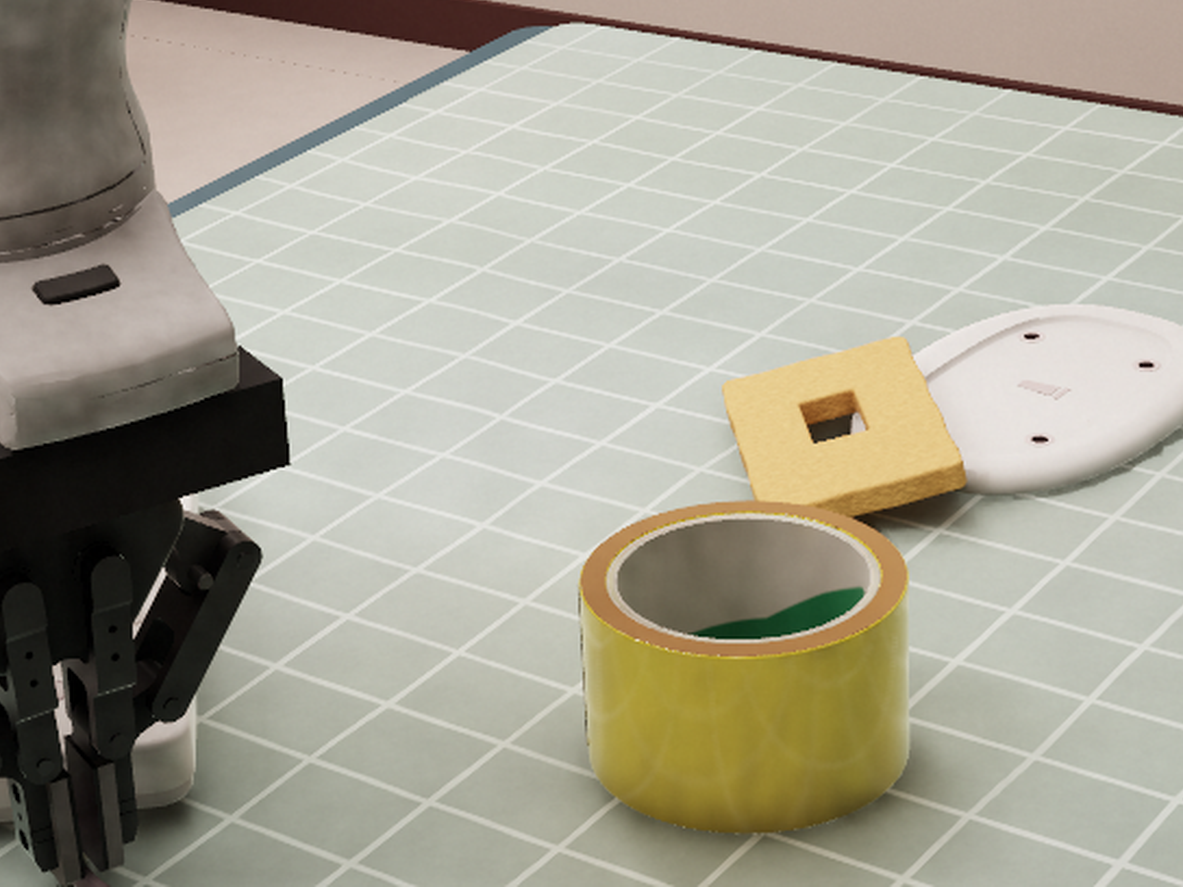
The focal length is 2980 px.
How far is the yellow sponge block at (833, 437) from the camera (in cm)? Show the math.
Physical size: about 7.4 cm
Opposite edges: (741, 462), (939, 409)
Size in pixels = sqrt((939 - 741)^2 + (462 - 409)^2) = 205 px
Depth = focal length * physical size / size in pixels = 2980 * 7.4 / 205 = 107.6 cm
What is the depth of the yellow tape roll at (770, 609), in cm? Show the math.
Physical size: about 9.7 cm
Opposite edges: (583, 667), (908, 667)
Size in pixels = 908 - 583 = 325 px
Depth = focal length * physical size / size in pixels = 2980 * 9.7 / 325 = 88.9 cm
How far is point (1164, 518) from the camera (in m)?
1.045
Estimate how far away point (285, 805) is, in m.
0.917
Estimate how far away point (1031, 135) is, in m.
1.395
